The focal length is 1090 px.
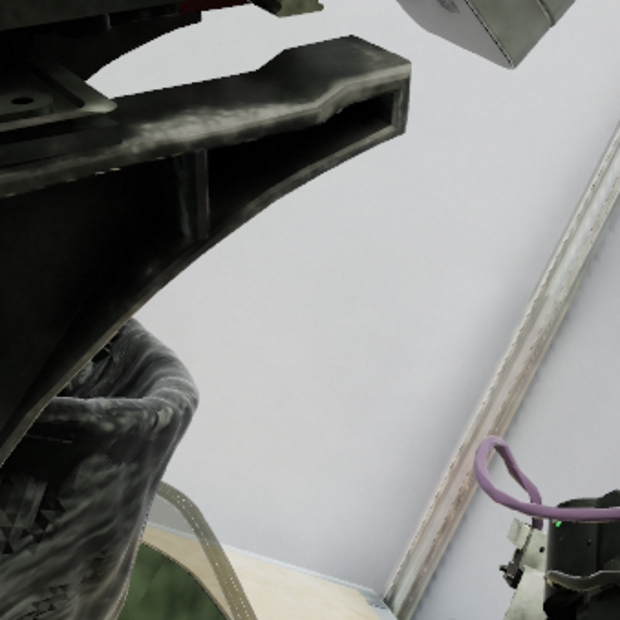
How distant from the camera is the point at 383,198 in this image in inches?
41.84

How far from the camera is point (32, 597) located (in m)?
0.259

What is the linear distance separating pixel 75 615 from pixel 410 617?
3.047 feet

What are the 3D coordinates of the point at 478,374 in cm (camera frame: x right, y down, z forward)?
(18.0, 6.9, 114.7)

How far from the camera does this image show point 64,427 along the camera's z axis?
9.71 inches

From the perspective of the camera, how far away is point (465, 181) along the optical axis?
1.086 m

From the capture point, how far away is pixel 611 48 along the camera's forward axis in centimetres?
109.8

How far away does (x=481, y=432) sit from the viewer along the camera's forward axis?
1.129m

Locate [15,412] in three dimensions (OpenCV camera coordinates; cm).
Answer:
(-5.1, 1.8, 19.3)

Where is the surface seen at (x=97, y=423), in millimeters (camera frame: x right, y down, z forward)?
(-49, 27, 255)

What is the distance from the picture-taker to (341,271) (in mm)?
1069

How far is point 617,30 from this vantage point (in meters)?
1.094

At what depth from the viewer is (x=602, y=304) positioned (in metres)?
1.096
